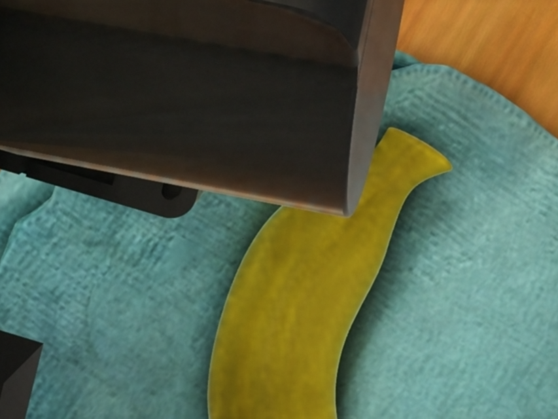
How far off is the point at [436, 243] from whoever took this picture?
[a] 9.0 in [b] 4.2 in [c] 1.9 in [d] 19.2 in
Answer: [d] 19.2 in
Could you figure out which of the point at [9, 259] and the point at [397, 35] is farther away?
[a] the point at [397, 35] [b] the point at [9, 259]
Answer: [b] the point at [9, 259]
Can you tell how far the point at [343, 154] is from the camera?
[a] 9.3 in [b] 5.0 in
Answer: [a] 9.3 in
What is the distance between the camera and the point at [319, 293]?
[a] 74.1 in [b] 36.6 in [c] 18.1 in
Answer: [c] 18.1 in
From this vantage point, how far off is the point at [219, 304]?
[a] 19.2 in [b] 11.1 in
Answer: [a] 19.2 in
